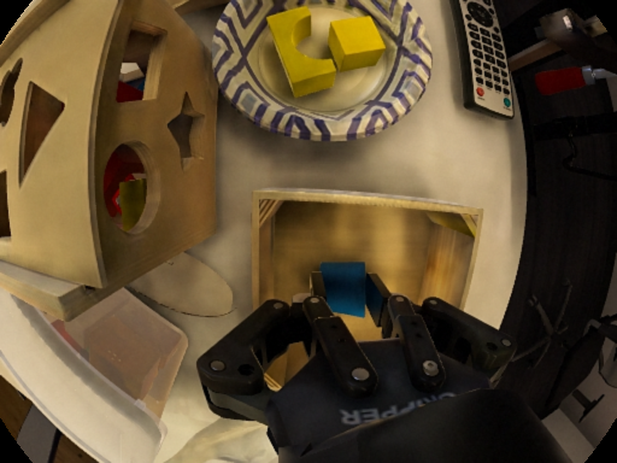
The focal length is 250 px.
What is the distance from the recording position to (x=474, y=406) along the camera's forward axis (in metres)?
0.03

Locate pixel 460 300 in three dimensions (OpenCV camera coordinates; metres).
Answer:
(0.095, 0.043, 0.131)

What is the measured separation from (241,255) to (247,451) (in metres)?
0.18

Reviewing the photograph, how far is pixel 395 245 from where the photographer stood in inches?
7.23

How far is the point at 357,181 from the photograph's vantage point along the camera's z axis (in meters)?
0.18

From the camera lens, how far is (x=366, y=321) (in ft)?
0.65

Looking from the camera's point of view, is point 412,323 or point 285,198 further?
point 285,198

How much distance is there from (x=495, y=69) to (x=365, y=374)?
238mm

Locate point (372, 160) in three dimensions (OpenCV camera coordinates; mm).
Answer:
(48, -52, 175)

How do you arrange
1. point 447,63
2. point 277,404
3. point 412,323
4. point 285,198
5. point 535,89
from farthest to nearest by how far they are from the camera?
1. point 535,89
2. point 447,63
3. point 285,198
4. point 412,323
5. point 277,404

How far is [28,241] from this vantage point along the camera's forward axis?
0.06 m

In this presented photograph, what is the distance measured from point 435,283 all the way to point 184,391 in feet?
0.94

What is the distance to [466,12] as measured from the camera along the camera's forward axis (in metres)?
0.12

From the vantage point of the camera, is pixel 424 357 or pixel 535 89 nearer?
pixel 424 357

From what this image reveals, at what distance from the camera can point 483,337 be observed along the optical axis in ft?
0.28

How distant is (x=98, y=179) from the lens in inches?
2.51

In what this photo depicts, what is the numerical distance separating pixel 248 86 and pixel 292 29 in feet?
0.16
